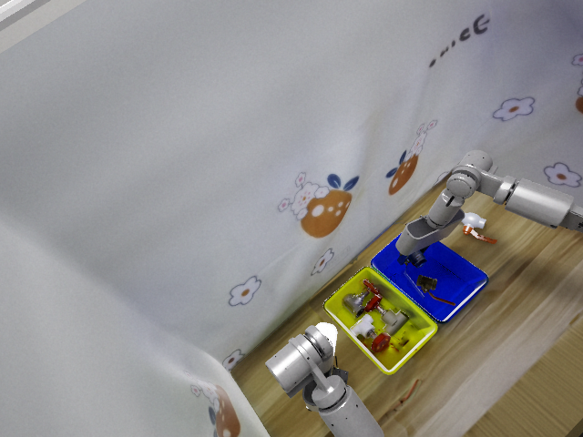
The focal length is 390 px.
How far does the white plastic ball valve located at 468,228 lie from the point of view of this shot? The distance between the lens and the white plastic ball valve located at 468,228 is 1148 mm.
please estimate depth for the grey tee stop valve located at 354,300 The grey tee stop valve located at 354,300 has a depth from the camera of 1095 mm.
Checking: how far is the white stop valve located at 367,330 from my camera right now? From the viewpoint of this photo, the white stop valve located at 367,330 is 1036 mm away.
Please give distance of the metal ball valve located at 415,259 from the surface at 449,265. The distance of the metal ball valve located at 415,259 from the surface at 449,265 is about 108 mm.
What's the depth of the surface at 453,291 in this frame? In camera coordinates, the surface at 453,291 has a depth of 1076 mm.
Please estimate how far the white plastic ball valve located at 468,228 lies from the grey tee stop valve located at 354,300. Taking depth into account, the white plastic ball valve located at 468,228 and the grey tee stop valve located at 354,300 are 398 mm apart.
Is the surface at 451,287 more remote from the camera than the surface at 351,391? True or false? true
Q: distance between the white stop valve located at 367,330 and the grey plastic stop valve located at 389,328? Going straight from the white stop valve located at 367,330 to the grey plastic stop valve located at 389,328 covers 57 mm.
